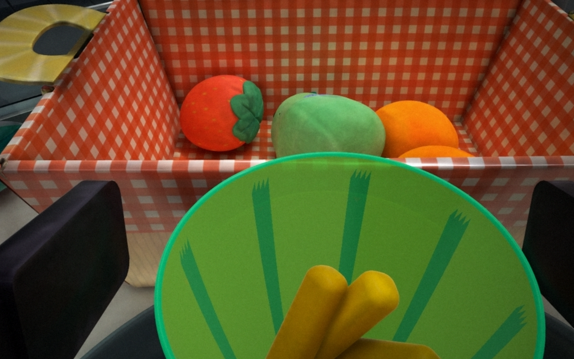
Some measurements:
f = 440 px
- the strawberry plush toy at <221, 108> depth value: 271 mm
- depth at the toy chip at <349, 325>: 131 mm
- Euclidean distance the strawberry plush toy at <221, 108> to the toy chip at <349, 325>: 175 mm
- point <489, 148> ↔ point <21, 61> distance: 267 mm
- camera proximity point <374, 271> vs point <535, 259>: Point <535, 259>
